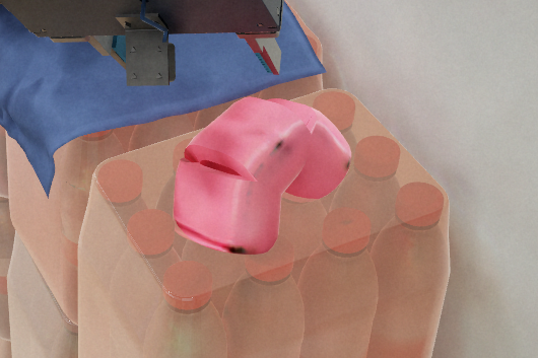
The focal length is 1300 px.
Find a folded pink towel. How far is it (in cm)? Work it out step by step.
Position in the image: (226, 189)
Edge pixels: (186, 235), (320, 111)
Apparent size = sqrt((320 - 186)**2 + (235 - 111)**2) = 183 px
True size ~ 12.9 cm
Depth = focal length * true size / apparent size = 1300 * 12.9 / 183 = 91.6 cm
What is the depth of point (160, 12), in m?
0.760
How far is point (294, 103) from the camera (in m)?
0.935
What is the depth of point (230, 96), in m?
1.021
